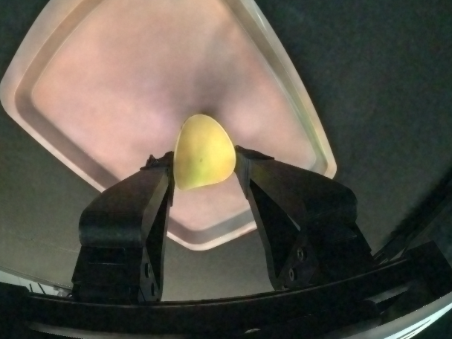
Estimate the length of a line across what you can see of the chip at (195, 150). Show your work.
Actual span ≈ 3.1 cm
Edge pixels: (174, 156), (232, 142)
Span in the image = sqrt((232 - 174)^2 + (156 - 142)^2) = 60 px
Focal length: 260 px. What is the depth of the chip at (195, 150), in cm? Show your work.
Depth = focal length * actual span / span in the image = 260 * 3.1 / 60 = 13.4 cm
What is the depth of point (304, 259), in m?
0.07
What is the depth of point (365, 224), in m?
0.27
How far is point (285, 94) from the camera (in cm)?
15.5
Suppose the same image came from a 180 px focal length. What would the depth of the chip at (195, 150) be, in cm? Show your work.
Depth = focal length * actual span / span in the image = 180 * 3.1 / 60 = 9.3 cm
